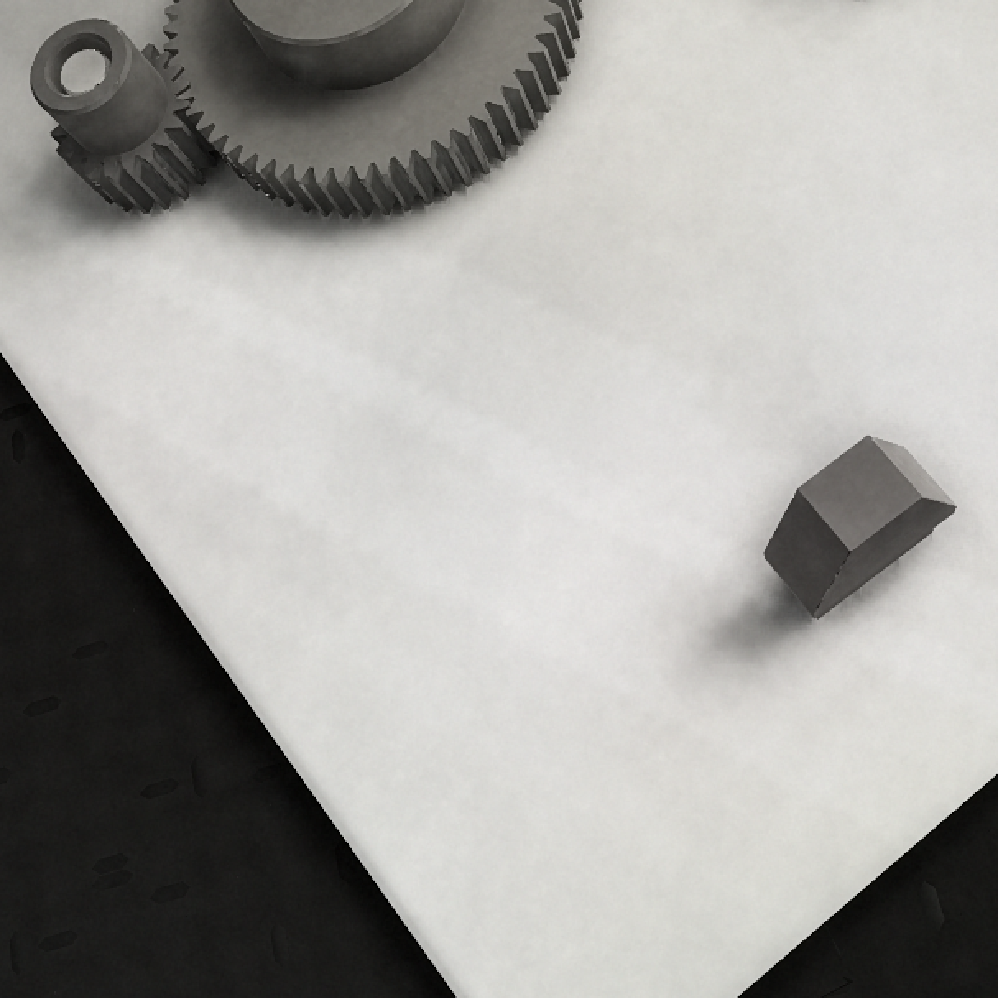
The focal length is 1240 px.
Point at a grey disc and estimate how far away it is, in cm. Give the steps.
Position in the image: (372, 76)
Opposite edges: (191, 87), (560, 87)
Apparent span = 560 - 191 = 369 px
True span ≈ 5.5 cm
Distance = focal length × true span / apparent span = 1240 × 5.5 / 369 = 18.5 cm
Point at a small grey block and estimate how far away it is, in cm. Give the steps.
Position in the image: (816, 553)
Opposite edges: (779, 576), (922, 466)
Apparent span = √((922 - 779)² + (576 - 466)²) = 180 px
True span ≈ 2.1 cm
Distance = focal length × true span / apparent span = 1240 × 2.1 / 180 = 14.5 cm
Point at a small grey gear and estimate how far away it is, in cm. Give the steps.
Position in the image: (153, 148)
Opposite edges: (57, 142), (190, 85)
Apparent span = √((190 - 57)² + (142 - 85)²) = 145 px
True span ≈ 2.3 cm
Distance = focal length × true span / apparent span = 1240 × 2.3 / 145 = 19.7 cm
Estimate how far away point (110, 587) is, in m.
0.185
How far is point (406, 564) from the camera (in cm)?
17.0
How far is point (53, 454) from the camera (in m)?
0.193
